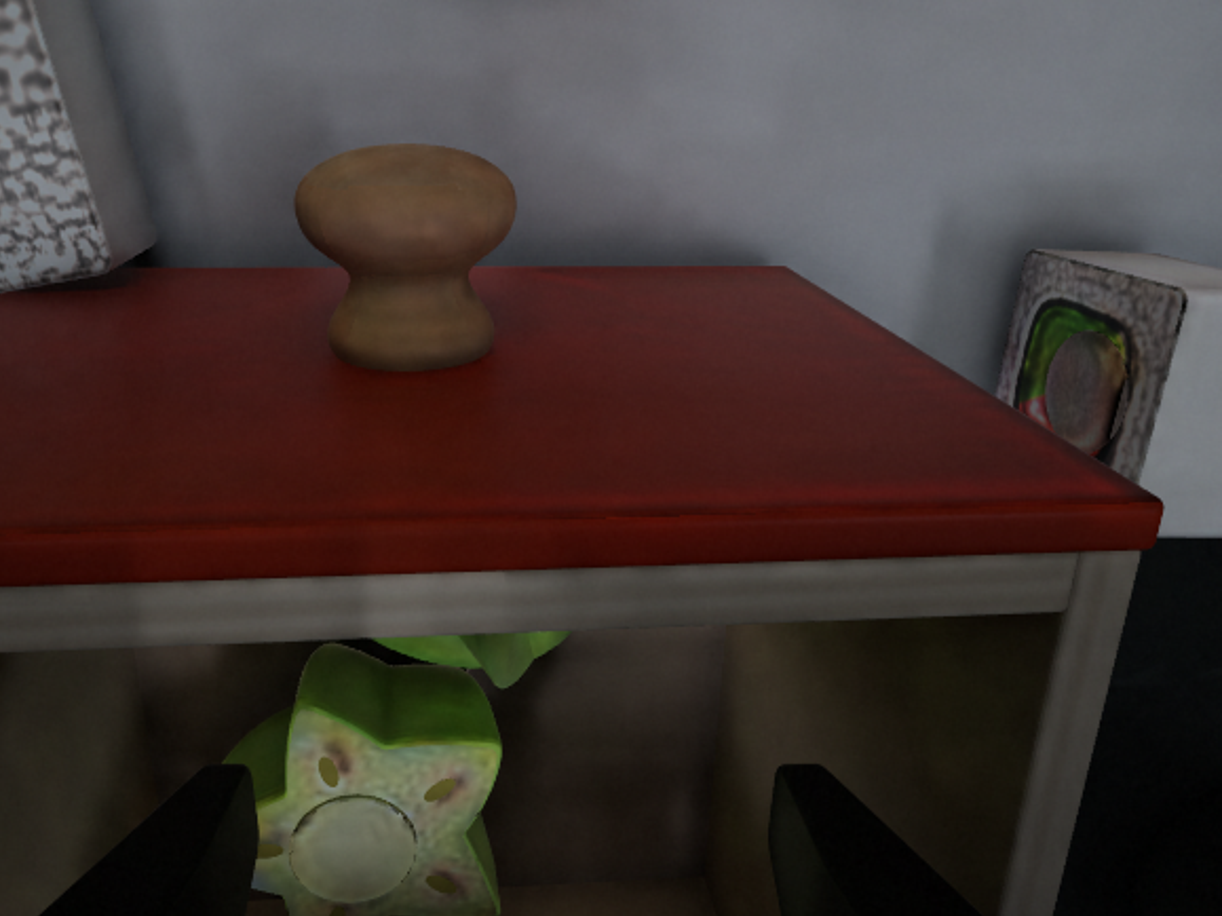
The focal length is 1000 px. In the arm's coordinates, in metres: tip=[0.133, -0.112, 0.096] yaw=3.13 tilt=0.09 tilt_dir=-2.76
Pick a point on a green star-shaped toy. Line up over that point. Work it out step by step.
Green star-shaped toy: at (353, 729)
Going straight down, the gripper lands at: (495, 629)
Error right in the picture ≈ -0.021 m
Error up in the picture ≈ -0.024 m
Picture right, in the arm's axes = (cos(yaw), sin(yaw)) = (cos(3.13), sin(3.13)) = (-1.000, 0.012)
Picture up, in the arm's axes = (-sin(yaw), cos(yaw)) = (-0.012, -1.000)
Move = error right × picture right + error up × picture up = -0.021 × (-1.000, 0.012) + (-0.024) × (-0.012, -1.000) = (0.021, 0.024) m
New position = tip + move = (0.133, -0.112) + (0.021, 0.024) = (0.154, -0.088) m
Length of the move = √(0.021² + 0.024²) = 0.032 m
Lined up before the move (within 0.02 m)? 0.032 ≥ 0.02, so no
